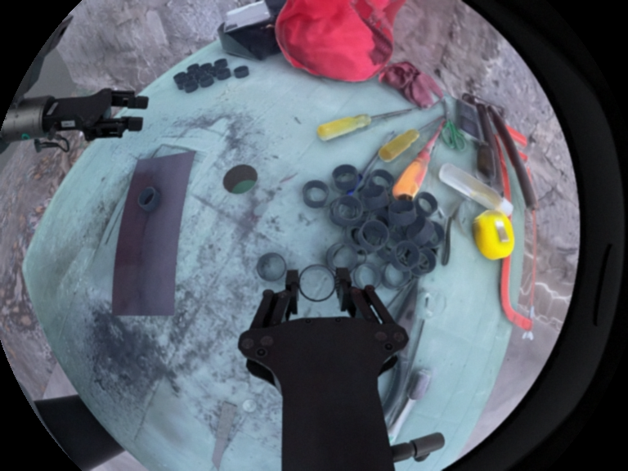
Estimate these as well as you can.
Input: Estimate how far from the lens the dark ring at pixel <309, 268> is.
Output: approx. 179 millimetres
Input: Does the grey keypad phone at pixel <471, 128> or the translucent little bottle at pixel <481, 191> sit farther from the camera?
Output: the grey keypad phone
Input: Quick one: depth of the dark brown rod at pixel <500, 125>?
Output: approx. 296 millimetres
